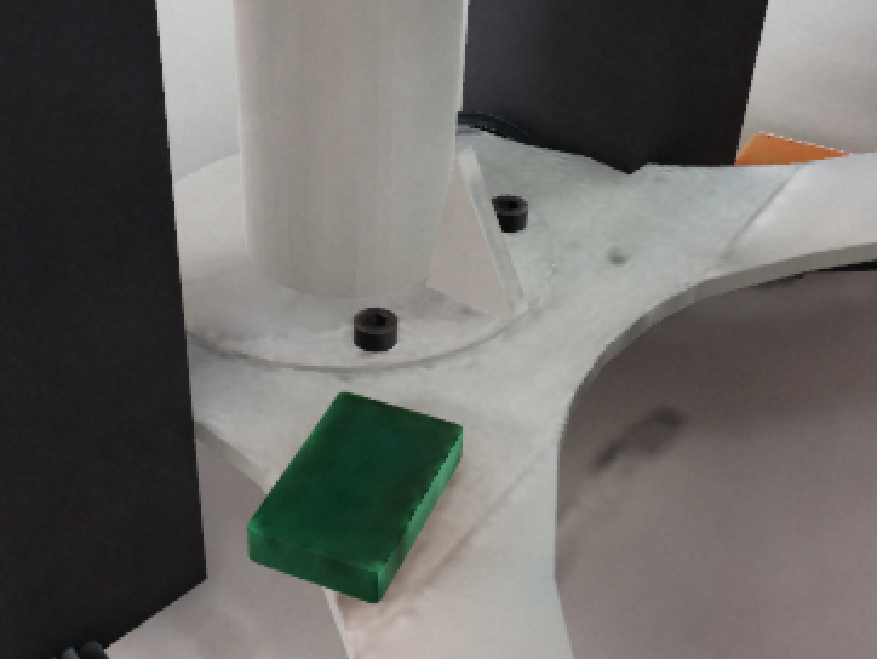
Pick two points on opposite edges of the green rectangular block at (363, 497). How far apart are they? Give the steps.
Physical size ≈ 6.6 cm
Opposite edges: (293, 457), (421, 530)
Apparent size = √((421 − 293)² + (530 − 457)²) = 147 px
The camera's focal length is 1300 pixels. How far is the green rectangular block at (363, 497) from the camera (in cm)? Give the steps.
Depth = focal length × physical size / apparent size = 1300 × 6.6 / 147 = 58.4 cm
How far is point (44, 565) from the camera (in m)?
0.594
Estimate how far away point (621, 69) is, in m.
0.798
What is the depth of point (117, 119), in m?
0.510
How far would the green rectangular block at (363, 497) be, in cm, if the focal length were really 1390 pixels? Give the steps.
Depth = focal length × physical size / apparent size = 1390 × 6.6 / 147 = 62.4 cm
